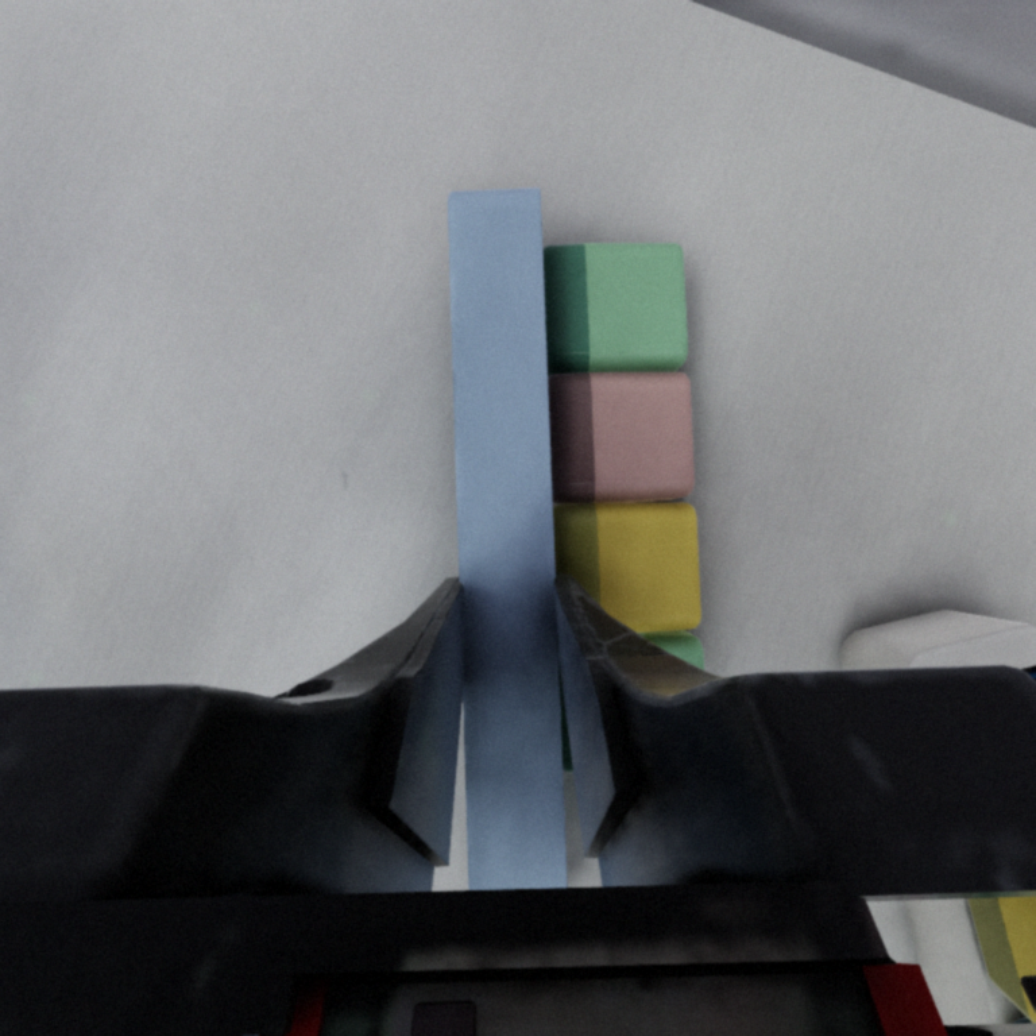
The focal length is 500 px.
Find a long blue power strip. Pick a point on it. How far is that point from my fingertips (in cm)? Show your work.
Where the fingertips would meet: pixel (507, 571), depth ≈ 14.2 cm
Long blue power strip: pixel (518, 808), depth ≈ 13.5 cm
Forward = object depth − fingertip depth = 13.5 − 14.2 = -0.7 cm
Right of the fingertips ≈ 0.3 cm
Down from the fingertips ≈ 6.4 cm
Straight-line distance = √(forward² + right² + down²) = √((-0.7)² + 0.3² + 6.4²) = 6.4 cm
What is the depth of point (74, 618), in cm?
18.2
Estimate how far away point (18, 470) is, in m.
0.185
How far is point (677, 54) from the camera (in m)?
0.189
